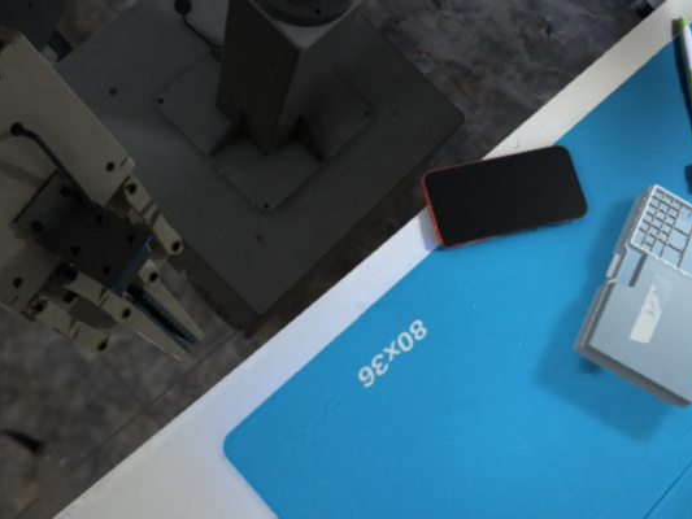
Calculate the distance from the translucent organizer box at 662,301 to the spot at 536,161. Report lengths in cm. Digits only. 17.4
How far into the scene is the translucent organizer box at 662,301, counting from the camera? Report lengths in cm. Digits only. 81.4
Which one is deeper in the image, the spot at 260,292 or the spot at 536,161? spot at 260,292
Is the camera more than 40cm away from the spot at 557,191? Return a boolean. True
